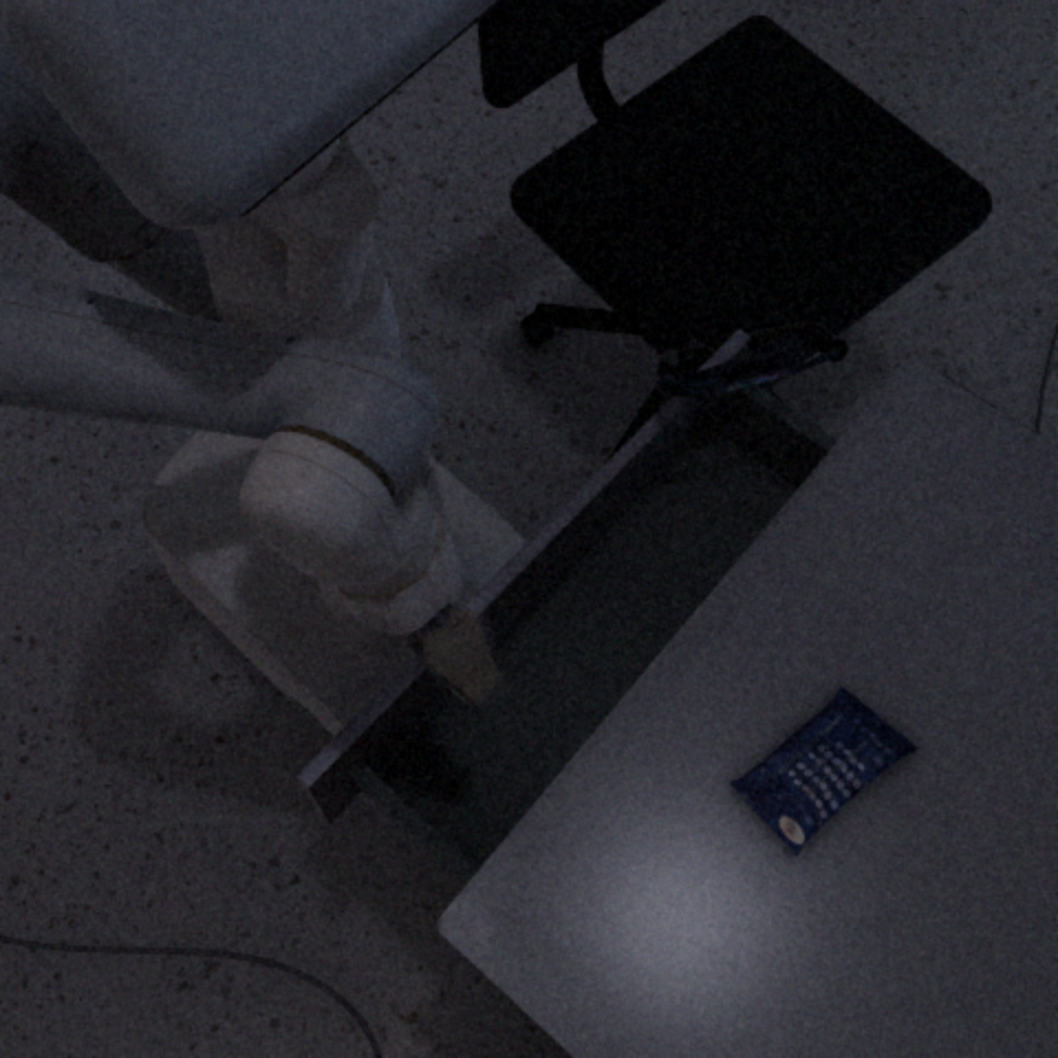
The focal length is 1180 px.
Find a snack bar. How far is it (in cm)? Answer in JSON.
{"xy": [865, 743], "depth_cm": 85.3}
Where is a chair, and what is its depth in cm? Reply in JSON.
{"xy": [776, 236], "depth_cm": 147.4}
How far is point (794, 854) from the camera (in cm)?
84.2
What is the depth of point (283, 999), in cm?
164.3
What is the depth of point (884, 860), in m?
0.835
